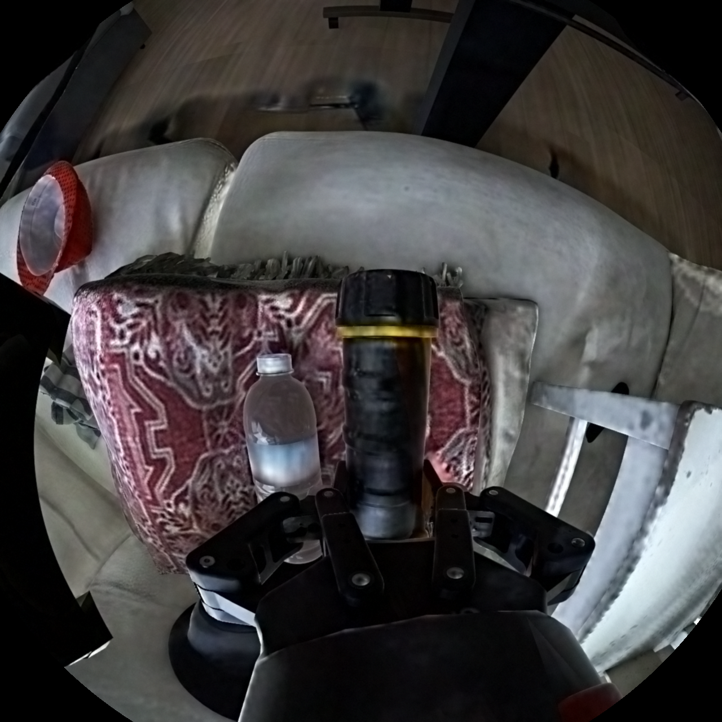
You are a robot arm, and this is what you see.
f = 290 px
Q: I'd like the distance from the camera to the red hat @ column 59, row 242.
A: approx. 0.297 m
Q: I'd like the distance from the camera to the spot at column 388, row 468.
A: approx. 0.130 m
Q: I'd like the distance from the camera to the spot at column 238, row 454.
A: approx. 0.240 m
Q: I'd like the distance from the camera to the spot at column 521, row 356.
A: approx. 0.288 m
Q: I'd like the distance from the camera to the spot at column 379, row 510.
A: approx. 0.133 m
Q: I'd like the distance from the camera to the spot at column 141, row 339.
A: approx. 0.171 m
